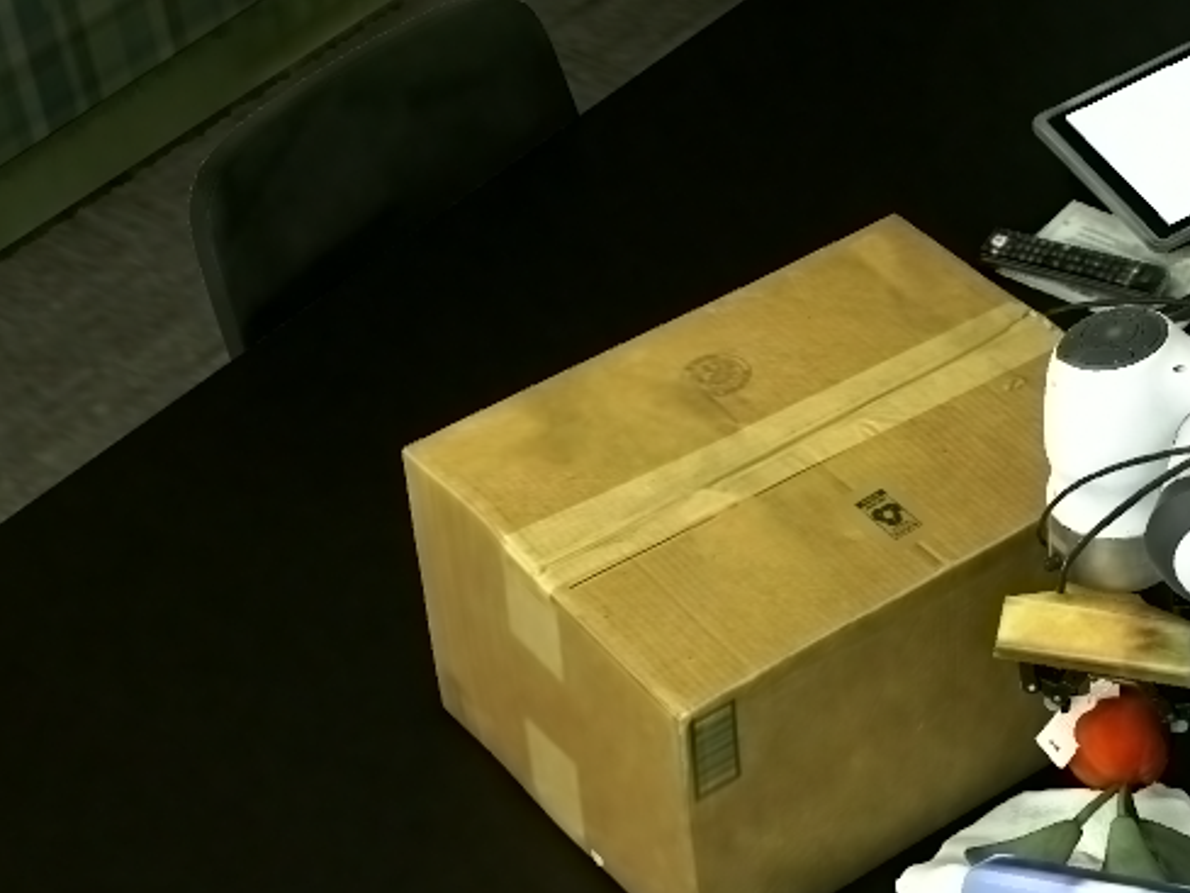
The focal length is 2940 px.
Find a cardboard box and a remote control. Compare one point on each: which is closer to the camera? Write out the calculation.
Cardboard box: at (777, 714), depth ~ 201.8 cm
Remote control: at (1018, 254), depth ~ 271.4 cm
Comparison: 201.8 < 271.4
Closer to the camera: cardboard box
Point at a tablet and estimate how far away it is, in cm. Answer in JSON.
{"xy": [1154, 130], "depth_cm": 276.4}
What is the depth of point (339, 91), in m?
2.78
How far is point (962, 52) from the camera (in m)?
2.99
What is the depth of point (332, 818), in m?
2.27
